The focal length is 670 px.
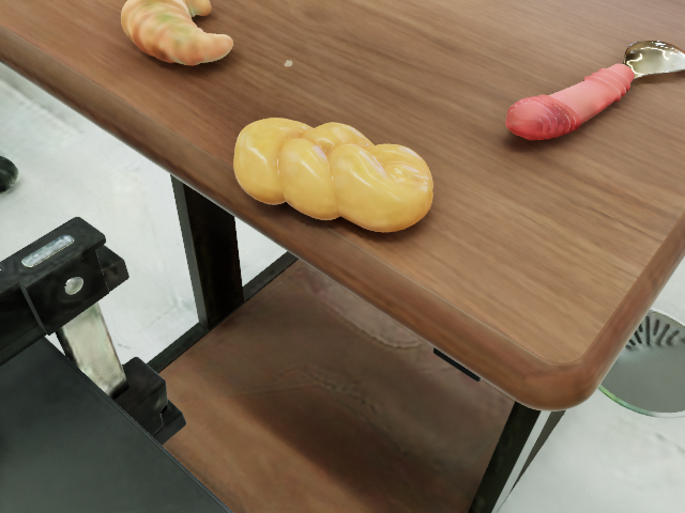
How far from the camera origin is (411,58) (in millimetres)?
334

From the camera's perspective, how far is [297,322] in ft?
3.591

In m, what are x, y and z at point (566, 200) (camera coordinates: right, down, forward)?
(0.089, -0.022, 0.266)

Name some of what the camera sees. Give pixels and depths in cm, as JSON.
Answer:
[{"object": "spoon", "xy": [585, 97], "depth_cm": 29.9}, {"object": "lumpy toy", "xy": [155, 30], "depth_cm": 31.0}]

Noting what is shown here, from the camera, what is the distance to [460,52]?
0.338 m

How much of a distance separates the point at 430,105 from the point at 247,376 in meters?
0.779

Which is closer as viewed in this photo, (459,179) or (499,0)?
(459,179)

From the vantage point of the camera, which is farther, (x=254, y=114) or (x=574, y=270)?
(x=254, y=114)

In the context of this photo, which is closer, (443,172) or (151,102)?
(443,172)

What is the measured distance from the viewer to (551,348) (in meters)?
0.217

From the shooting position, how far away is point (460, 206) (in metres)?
0.261

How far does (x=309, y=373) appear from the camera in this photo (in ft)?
3.375

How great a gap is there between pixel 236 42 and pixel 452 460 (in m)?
0.749

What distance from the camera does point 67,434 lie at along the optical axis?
22.9 cm

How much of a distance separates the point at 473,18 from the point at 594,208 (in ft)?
0.496

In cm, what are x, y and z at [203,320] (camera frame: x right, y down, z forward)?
(-21.9, 10.1, 106.1)

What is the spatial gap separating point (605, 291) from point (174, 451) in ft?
2.666

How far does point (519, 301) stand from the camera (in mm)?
230
